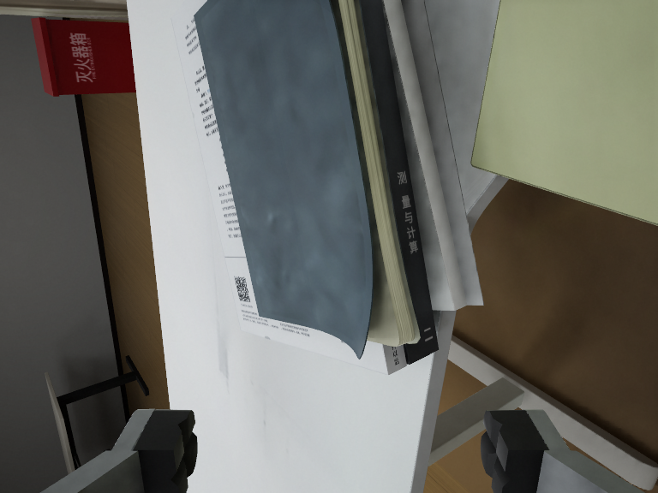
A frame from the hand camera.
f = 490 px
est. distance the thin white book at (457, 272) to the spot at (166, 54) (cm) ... 44.8
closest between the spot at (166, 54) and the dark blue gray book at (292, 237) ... dark blue gray book at (292, 237)
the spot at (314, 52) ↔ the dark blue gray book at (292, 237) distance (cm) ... 10.4
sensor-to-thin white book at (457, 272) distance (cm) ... 27.3
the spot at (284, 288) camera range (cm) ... 30.9
